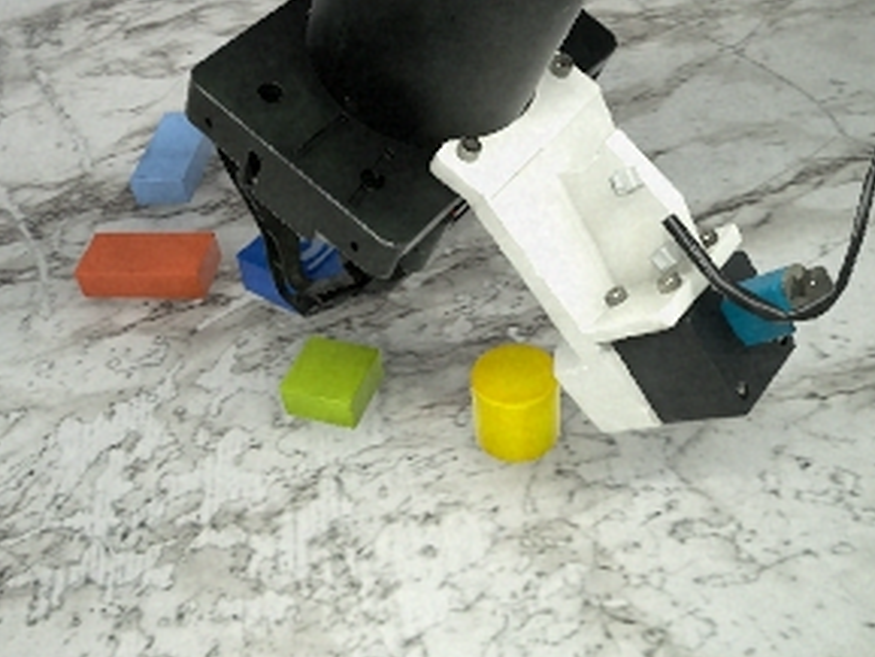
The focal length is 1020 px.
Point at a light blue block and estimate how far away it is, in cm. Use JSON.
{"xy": [155, 180], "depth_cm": 49.7}
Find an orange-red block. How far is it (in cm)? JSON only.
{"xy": [104, 264], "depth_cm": 45.7}
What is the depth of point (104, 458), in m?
0.399
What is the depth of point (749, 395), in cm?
23.9
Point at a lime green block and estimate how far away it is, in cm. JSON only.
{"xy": [331, 364], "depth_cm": 38.9}
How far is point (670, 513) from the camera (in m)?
0.336
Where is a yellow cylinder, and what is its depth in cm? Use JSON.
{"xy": [525, 434], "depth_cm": 34.9}
